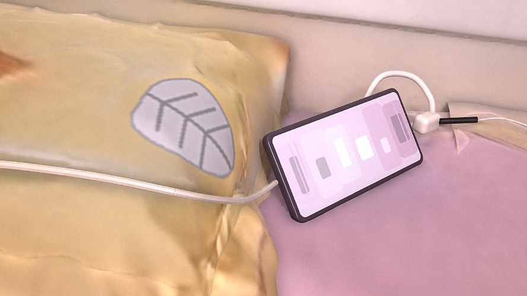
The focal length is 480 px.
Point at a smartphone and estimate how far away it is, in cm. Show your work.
Position in the image: (361, 143)
Edges: (350, 102), (390, 179)
Span in pixels = √((390 - 350)² + (179 - 102)²) = 87 px
Physical span ≈ 7.9 cm
Depth = focal length · physical span / span in pixels = 480 · 7.9 / 87 = 43.6 cm
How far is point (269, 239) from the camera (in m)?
0.343
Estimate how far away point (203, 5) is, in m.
0.542
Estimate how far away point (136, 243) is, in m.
0.273
